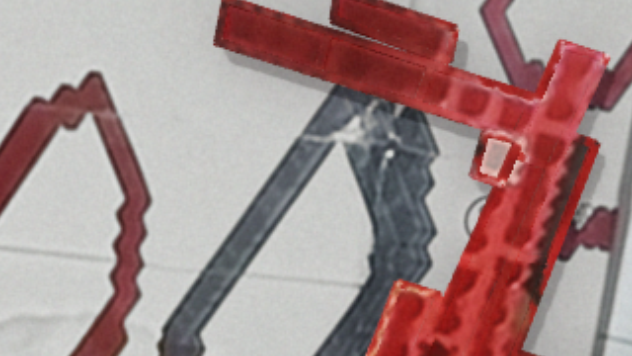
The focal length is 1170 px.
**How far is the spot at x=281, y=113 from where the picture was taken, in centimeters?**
19 centimeters

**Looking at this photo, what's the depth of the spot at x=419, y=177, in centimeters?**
19 centimeters

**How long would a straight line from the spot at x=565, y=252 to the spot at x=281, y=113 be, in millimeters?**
50 millimeters

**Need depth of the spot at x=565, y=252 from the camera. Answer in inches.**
7 inches

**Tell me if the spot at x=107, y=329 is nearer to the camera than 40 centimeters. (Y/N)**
Y

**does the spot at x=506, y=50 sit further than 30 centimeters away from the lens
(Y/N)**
N

